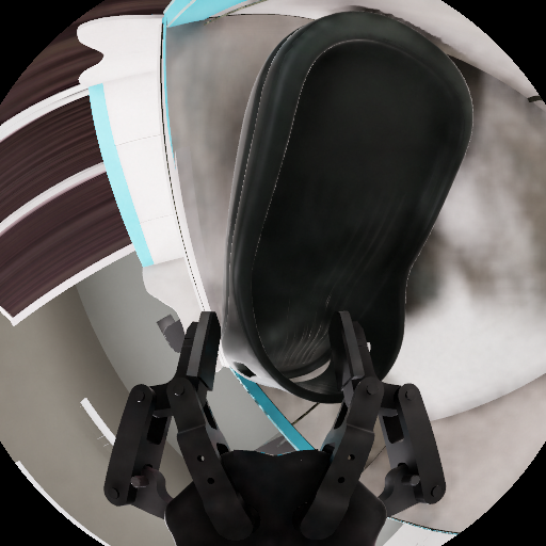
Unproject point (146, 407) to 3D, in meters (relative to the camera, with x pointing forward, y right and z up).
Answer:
(0.069, -0.052, -0.055)

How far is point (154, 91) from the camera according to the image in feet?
0.510

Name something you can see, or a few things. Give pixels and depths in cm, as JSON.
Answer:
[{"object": "black slide", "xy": [371, 135], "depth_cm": 6.0}]

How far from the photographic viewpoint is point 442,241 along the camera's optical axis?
0.292ft

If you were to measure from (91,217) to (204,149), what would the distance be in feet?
3.375

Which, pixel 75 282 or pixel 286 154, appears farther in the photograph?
pixel 75 282

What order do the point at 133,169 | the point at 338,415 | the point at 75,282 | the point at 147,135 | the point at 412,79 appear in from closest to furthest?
the point at 412,79 → the point at 338,415 → the point at 147,135 → the point at 133,169 → the point at 75,282

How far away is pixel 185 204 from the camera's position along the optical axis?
82 millimetres

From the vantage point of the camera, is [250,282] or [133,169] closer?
[250,282]

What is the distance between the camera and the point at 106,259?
34.90 inches

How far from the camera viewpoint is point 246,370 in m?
0.161

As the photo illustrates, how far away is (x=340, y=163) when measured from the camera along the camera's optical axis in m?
0.067

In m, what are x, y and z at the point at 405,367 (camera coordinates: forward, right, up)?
(0.144, 0.107, -0.076)

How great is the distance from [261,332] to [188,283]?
0.203m

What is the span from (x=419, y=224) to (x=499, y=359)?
100mm

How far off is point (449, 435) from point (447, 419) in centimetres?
2.3

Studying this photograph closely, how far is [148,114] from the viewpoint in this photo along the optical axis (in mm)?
173

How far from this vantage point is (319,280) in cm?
11.4
